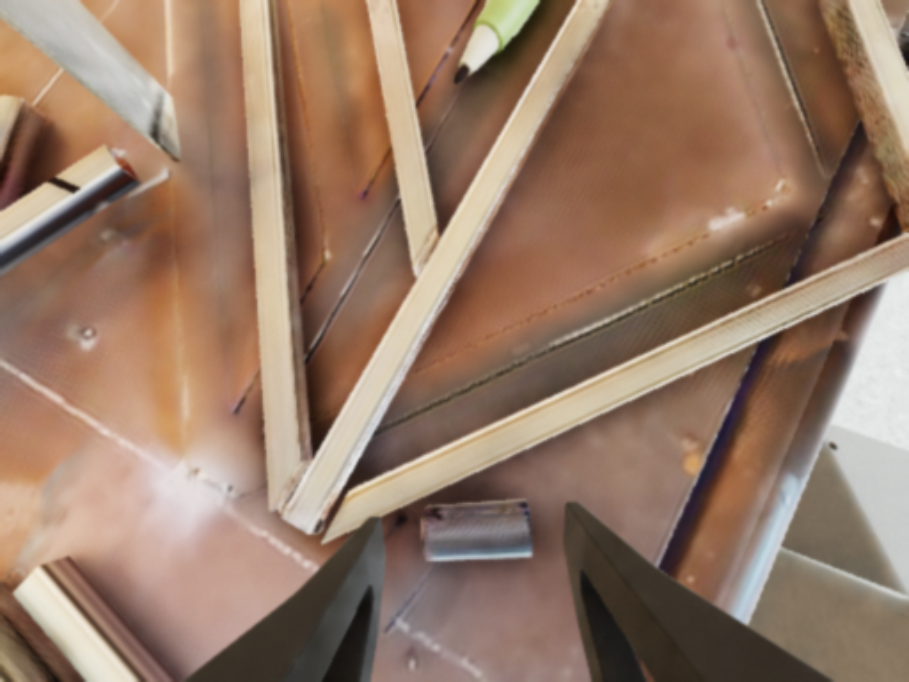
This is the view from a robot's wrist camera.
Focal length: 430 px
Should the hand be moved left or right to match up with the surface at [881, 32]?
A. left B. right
B. right

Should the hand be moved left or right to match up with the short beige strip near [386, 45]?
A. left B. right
A. left

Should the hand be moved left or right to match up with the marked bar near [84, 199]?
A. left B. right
A. left

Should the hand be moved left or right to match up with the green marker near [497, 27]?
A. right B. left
A. right

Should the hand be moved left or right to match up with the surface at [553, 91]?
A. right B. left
A. right

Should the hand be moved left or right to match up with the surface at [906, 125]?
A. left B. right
B. right

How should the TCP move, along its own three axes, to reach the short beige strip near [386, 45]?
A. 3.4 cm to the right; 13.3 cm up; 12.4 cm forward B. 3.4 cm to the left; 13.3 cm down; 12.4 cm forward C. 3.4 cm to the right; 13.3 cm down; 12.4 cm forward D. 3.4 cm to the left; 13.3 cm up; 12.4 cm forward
D. 3.4 cm to the left; 13.3 cm up; 12.4 cm forward

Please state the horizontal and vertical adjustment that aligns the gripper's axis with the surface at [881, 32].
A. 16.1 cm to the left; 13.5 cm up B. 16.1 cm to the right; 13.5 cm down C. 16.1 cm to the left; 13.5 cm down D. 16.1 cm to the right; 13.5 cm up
D. 16.1 cm to the right; 13.5 cm up

